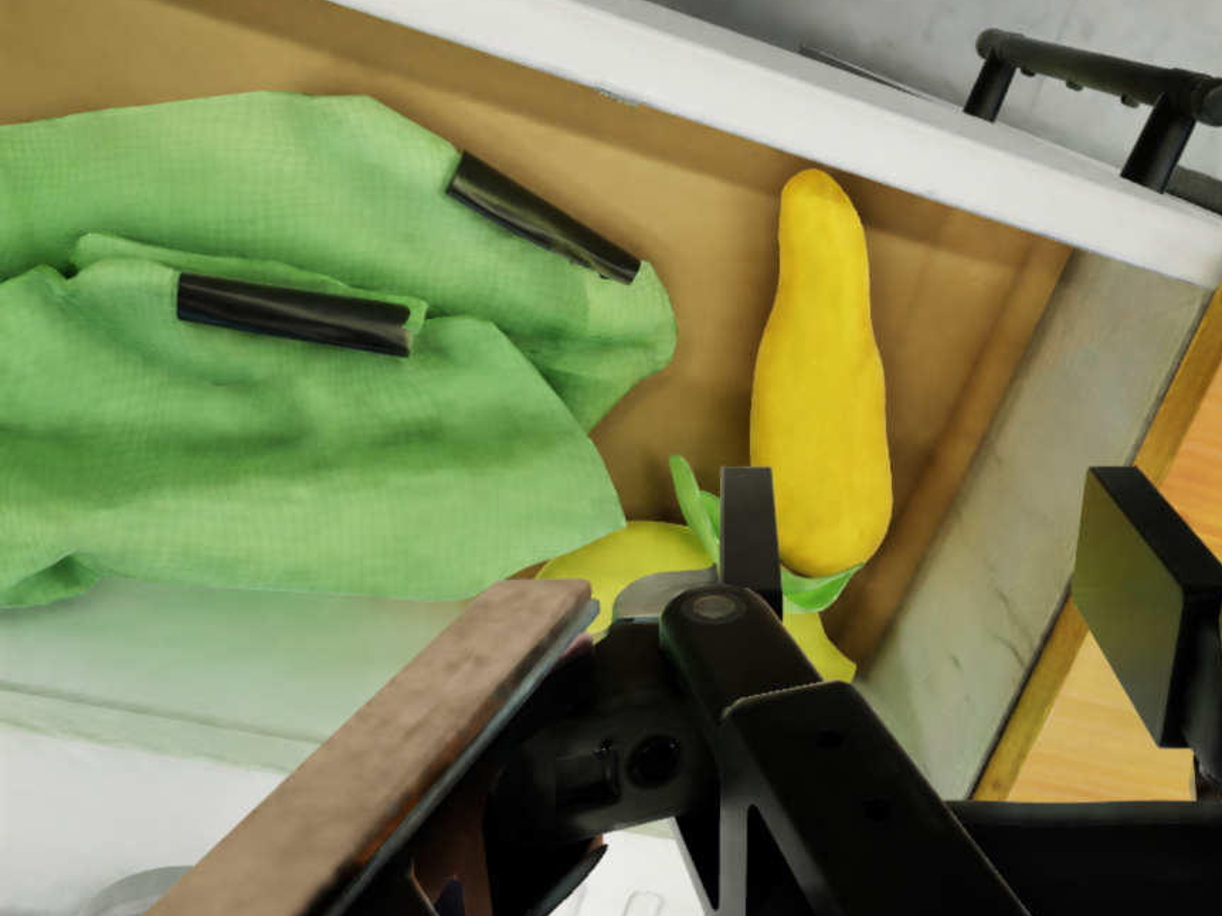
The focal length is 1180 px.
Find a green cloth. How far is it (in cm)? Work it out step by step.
Position in the image: (377, 445)
Edge pixels: (333, 96), (340, 593)
Apparent span = sqrt((340 - 333)^2 + (593 - 96)^2) = 497 px
Real span: about 10.9 cm
Depth = focal length * real span / apparent span = 1180 * 10.9 / 497 = 25.9 cm
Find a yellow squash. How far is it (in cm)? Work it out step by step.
Position in the image: (830, 365)
Edge pixels: (799, 173), (830, 604)
Apparent span = sqrt((830 - 799)^2 + (604 - 173)^2) = 432 px
Real span: about 11.1 cm
Depth = focal length * real span / apparent span = 1180 * 11.1 / 432 = 30.3 cm
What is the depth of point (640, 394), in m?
0.310
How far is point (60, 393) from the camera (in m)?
0.275
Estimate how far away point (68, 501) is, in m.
0.245
